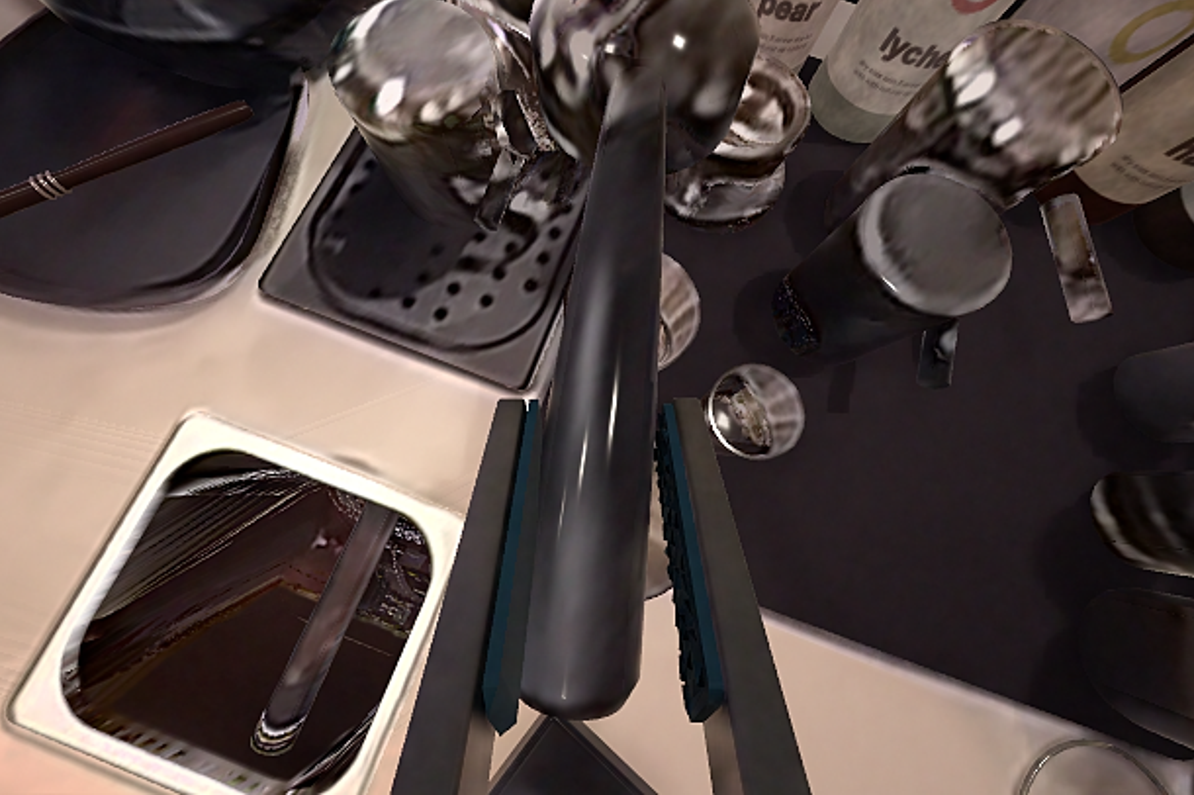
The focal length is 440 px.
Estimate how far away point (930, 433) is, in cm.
26.0
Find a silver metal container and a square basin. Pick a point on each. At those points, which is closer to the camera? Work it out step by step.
Silver metal container: at (425, 112), depth ≈ 19.4 cm
Square basin: at (224, 682), depth ≈ 26.1 cm
Depths: 19.4 < 26.1
Answer: silver metal container
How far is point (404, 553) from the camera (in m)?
0.370
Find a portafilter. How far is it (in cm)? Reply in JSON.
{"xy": [644, 63], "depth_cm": 11.7}
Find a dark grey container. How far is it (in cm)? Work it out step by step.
Pixel: (856, 284)
Edge pixels: (825, 238), (962, 316)
Apparent size = √((962 − 825)² + (316 − 238)²) = 158 px
Physical size ≈ 6.8 cm
Depth = focal length × physical size ÷ apparent size = 440 × 6.8 ÷ 158 = 18.9 cm
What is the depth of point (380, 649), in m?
0.353
